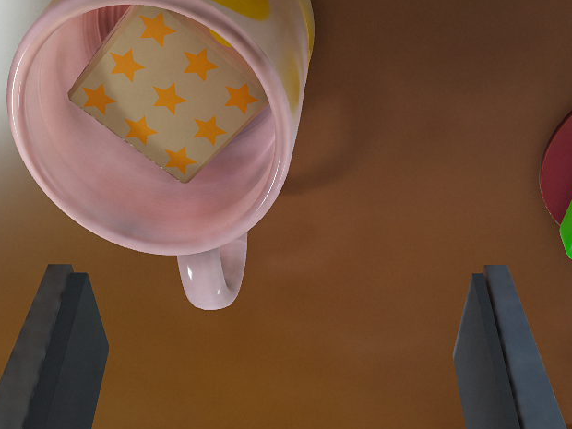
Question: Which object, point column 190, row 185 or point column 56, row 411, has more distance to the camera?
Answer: Point column 190, row 185 is farther.

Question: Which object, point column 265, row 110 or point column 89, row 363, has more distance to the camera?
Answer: Point column 265, row 110 is farther.

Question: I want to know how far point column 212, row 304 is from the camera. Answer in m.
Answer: The depth is 0.299 m.

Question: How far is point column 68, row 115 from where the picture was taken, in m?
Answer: Roughly 0.283 m.

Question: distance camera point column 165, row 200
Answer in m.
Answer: It's 0.292 m away.

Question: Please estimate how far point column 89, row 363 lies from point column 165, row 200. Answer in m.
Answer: They're about 0.161 m apart.

